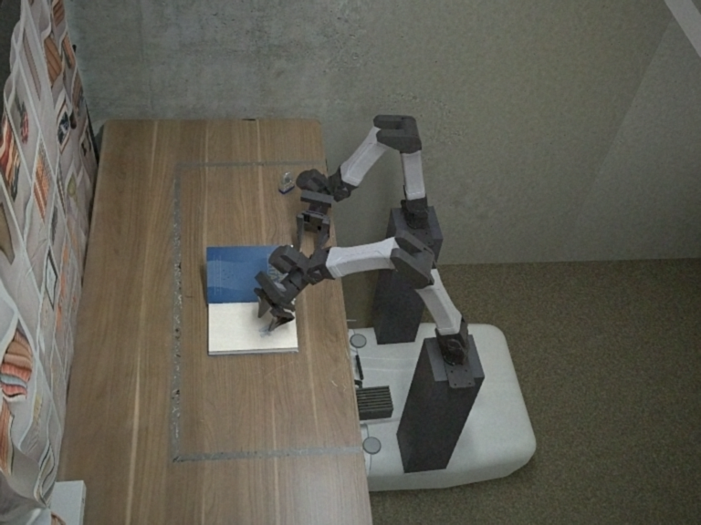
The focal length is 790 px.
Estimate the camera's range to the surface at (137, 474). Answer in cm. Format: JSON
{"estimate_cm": 187}

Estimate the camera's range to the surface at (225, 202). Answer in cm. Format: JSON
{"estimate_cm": 246}

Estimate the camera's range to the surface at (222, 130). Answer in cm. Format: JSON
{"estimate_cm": 267}

